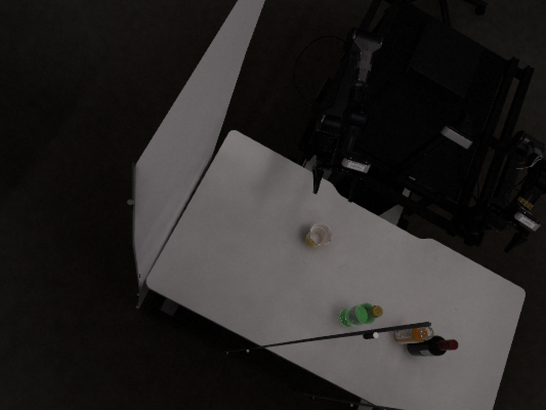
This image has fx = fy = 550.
The surface at (0, 388) sits 2.14 m from the camera.
Of the two, the surface at (77, 111) and the surface at (297, 220), the farther is the surface at (77, 111).
The camera is separated from the green plastic soda bottle located at (350, 317) by 1.66 m.
